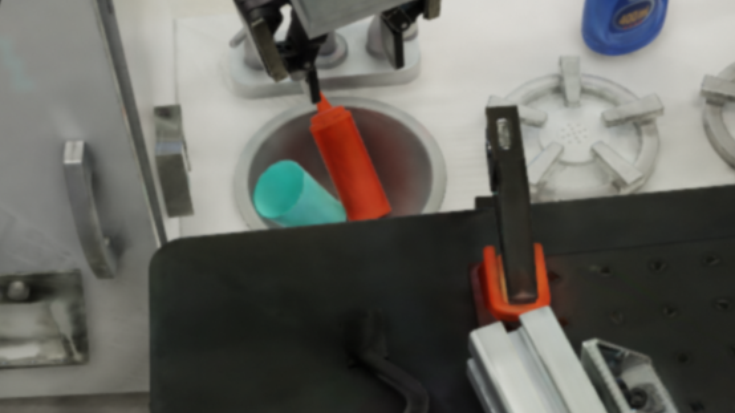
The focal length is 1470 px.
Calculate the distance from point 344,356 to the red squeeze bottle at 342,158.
48.1cm.
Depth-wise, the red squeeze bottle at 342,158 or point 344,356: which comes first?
Point 344,356.
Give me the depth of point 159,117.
100.4cm.
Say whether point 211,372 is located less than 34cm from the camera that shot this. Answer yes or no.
No.
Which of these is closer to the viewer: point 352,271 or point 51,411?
Point 352,271.
